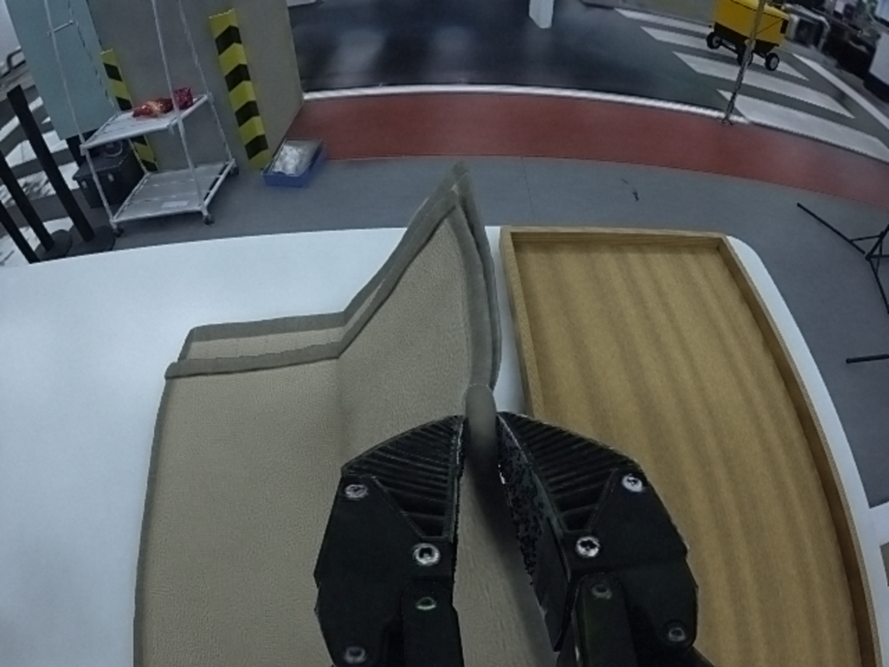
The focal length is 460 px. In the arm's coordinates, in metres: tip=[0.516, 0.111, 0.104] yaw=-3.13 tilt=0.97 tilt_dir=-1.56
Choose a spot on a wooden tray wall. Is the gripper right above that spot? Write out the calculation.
Wooden tray wall: pixel (831, 485)
Where the gripper would land: (462, 538)
Error right in the image ≈ 0.307 m
Error up in the image ≈ -0.002 m
Image right, in the arm's axes = (cos(yaw), sin(yaw)) = (cos(-3.13), sin(-3.13)) = (-1.000, -0.012)
Image up, in the arm's axes = (-sin(yaw), cos(yaw)) = (0.012, -1.000)
Move = error right × image right + error up × image up = 0.307 × (-1.000, -0.012) + (-0.002) × (0.012, -1.000) = (-0.307, -0.002) m
New position = tip + move = (0.516, 0.111) + (-0.307, -0.002) = (0.209, 0.109) m
Distance to move = √((-0.307)² + (-0.002)²) = 0.307 m
Lined up (within 0.02 m)? 0.307 ≥ 0.02, so no
